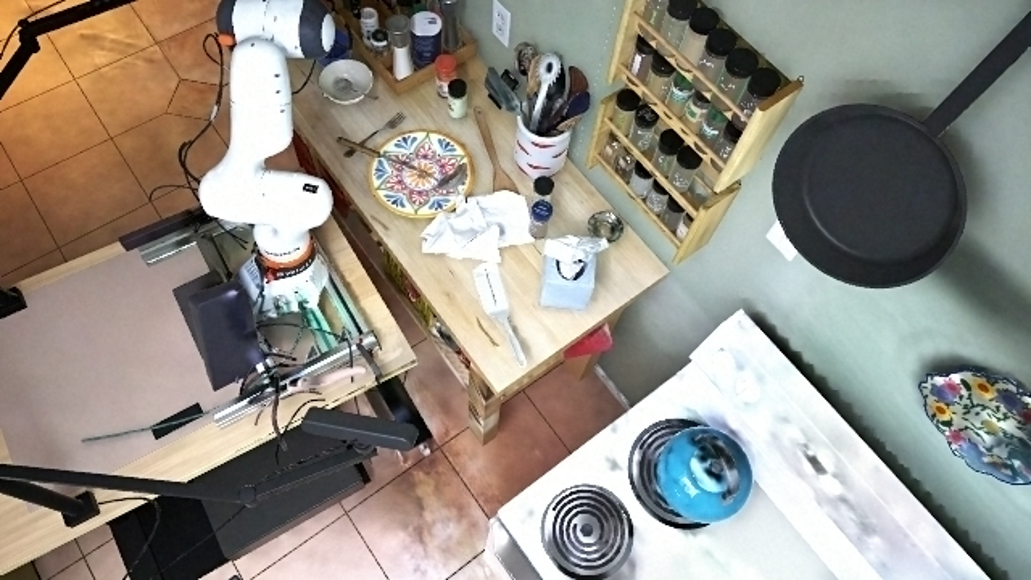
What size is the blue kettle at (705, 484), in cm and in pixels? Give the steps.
True size ≈ 19.5 cm
Opposite edges: (705, 427), (705, 523)
Apparent size = 523 − 427 = 96 px
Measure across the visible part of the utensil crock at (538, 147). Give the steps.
True size ≈ 12.7 cm
Opposite edges: (515, 142), (565, 154)
Apparent size = √((565 − 515)² + (154 − 142)²) = 51 px
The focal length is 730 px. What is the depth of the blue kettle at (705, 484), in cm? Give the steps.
Distance from the camera = focal length × true size / apparent size = 730 × 19.5 / 96 = 148.3 cm
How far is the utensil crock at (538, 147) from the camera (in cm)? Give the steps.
Distance from the camera = focal length × true size / apparent size = 730 × 12.7 / 51 = 181.8 cm
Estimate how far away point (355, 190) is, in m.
1.857
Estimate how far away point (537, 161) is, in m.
1.831
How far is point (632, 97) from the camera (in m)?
1.483
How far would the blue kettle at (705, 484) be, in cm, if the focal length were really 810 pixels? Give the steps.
Distance from the camera = focal length × true size / apparent size = 810 × 19.5 / 96 = 164.5 cm
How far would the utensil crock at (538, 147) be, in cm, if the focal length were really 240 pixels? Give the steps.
Distance from the camera = focal length × true size / apparent size = 240 × 12.7 / 51 = 59.8 cm
